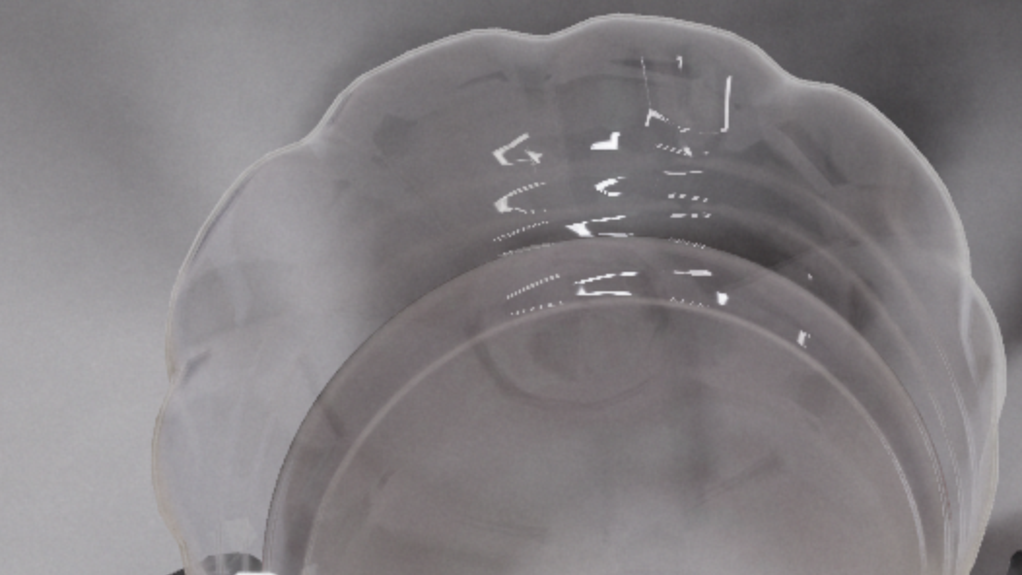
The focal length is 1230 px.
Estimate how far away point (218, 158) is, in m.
0.13
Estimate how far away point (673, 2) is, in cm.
10.9
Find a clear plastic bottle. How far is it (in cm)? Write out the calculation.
Location: (541, 453)
Edges: (167, 391), (1006, 391)
Span in the image = 1006 - 167 = 839 px
Physical span ≈ 5.6 cm
Depth = focal length * physical span / span in the image = 1230 * 5.6 / 839 = 8.2 cm
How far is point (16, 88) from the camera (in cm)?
11.9
